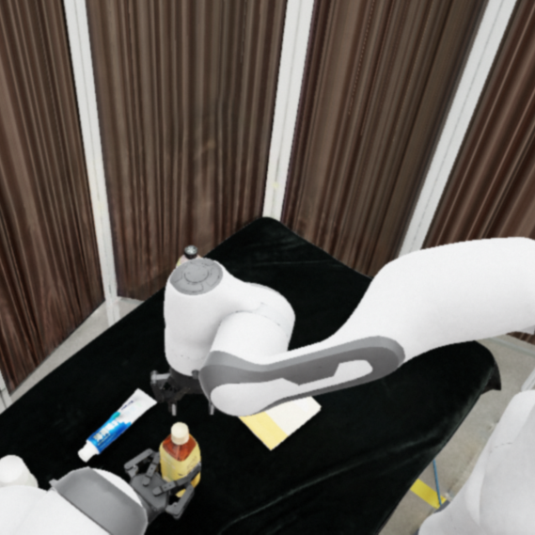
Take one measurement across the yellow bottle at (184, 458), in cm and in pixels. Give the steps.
Real size ~ 7.1 cm
Edge pixels: (161, 458), (200, 458)
Apparent size = 200 - 161 = 39 px
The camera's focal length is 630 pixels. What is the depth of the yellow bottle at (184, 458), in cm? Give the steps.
Distance = focal length * real size / apparent size = 630 * 7.1 / 39 = 114.7 cm
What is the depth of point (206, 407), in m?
1.355
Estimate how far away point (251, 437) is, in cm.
130.8
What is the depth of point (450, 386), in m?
1.395
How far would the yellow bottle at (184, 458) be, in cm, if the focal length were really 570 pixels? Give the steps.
Distance = focal length * real size / apparent size = 570 * 7.1 / 39 = 103.8 cm
